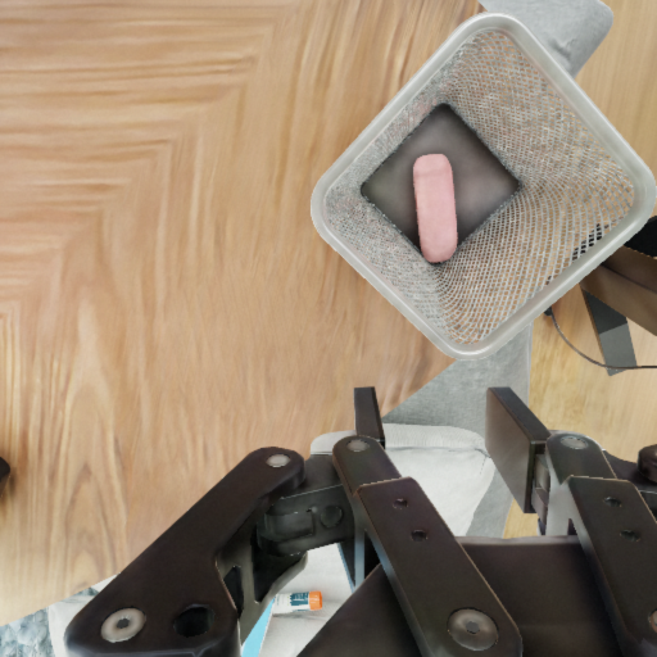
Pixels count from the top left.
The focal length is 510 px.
Tell me whether the pink eraser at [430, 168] sits left of the fingers. Answer: no
For the fingers to point straight at the mesh container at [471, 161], how much horizontal and vertical travel is needed? Answer: right: 0.046 metres / up: 0.088 metres
Align with the point at [343, 158]: left or right? Answer: left
Give the fingertip-relative position of the point at [376, 91], gripper frame. Answer: left: 0.008 metres / up: 0.124 metres / forward: 0.148 metres
Gripper vs the point at [343, 158] in the camera picture: move up or move down to point straight at it? Answer: up
